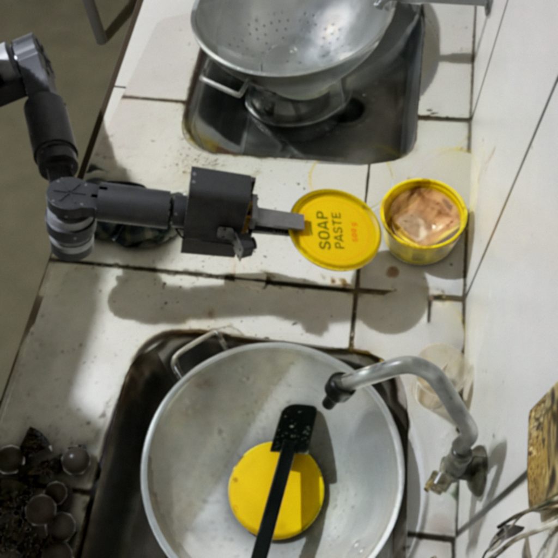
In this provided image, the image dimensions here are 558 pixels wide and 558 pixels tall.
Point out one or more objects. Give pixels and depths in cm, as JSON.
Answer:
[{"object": "yellow printed lid", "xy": [341, 246], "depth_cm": 93.3}, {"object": "black spatula", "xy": [289, 439], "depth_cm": 95.3}, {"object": "yellow soap tub", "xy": [436, 210], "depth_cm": 104.6}, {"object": "silver sink faucet", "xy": [342, 384], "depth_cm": 63.8}]

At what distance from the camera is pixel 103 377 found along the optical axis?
3.221 ft

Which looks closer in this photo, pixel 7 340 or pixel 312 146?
pixel 312 146

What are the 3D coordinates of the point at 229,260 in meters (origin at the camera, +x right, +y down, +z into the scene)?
(-0.074, -0.027, 1.061)

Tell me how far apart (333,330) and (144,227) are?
316 millimetres

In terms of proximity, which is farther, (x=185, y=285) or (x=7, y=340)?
(x=7, y=340)

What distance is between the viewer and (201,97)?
1.236m

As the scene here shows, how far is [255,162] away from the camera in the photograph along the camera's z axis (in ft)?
3.757

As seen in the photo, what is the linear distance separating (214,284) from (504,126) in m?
0.447

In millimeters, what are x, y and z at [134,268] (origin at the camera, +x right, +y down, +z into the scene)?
(-213, -15, 1060)

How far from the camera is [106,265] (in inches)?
41.93

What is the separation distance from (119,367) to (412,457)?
1.348ft

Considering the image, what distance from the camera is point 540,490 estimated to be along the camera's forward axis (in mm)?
508

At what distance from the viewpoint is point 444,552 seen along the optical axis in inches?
33.81

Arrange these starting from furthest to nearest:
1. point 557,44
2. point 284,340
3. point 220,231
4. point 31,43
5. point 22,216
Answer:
1. point 22,216
2. point 31,43
3. point 284,340
4. point 220,231
5. point 557,44

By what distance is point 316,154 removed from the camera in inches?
51.99

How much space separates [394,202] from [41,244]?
4.327 feet

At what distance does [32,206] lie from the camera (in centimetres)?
212.4
